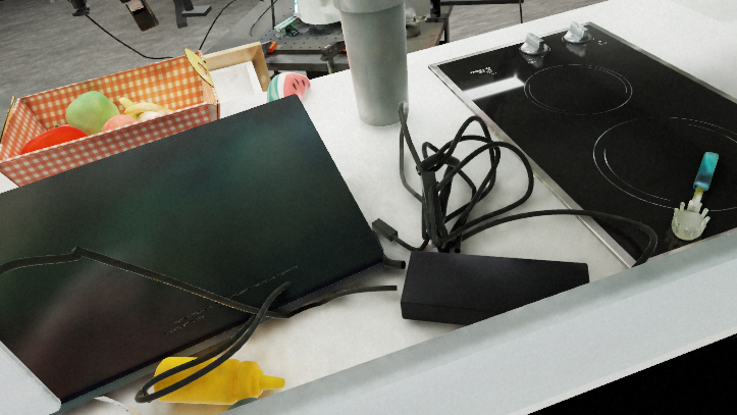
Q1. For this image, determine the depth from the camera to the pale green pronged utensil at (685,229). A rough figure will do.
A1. Approx. 0.49 metres

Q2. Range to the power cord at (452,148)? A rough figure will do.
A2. Approx. 0.55 metres

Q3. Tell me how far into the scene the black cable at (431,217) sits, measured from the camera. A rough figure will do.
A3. Approx. 0.51 metres

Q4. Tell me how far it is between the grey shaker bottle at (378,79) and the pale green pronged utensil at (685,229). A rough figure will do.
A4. Approx. 0.39 metres

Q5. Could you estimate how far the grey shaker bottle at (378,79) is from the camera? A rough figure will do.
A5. Approx. 0.68 metres

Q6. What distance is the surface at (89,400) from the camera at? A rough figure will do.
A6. Approx. 0.45 metres

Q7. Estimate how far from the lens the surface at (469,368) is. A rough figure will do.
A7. Approx. 0.34 metres

